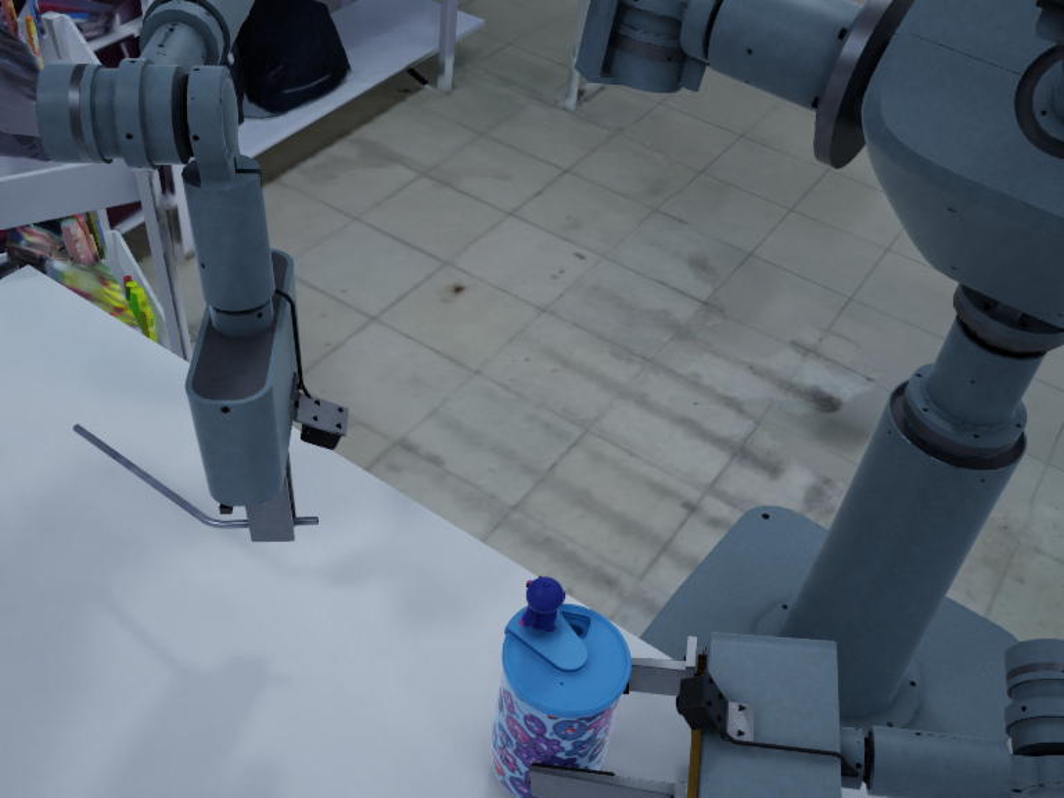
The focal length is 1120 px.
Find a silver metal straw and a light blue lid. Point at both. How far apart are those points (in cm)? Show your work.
Silver metal straw: at (186, 503), depth ≈ 79.9 cm
Light blue lid: at (577, 654), depth ≈ 67.8 cm
Offset across the image ≈ 28.5 cm
Depth offset = 79.9 - 67.8 = 12.1 cm
Total distance = √(offset across the image² + depth offset²) = √(28.5² + 12.1²) = 31.0 cm
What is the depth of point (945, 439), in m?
1.253
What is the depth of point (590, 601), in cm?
213.2
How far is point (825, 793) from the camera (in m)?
0.658
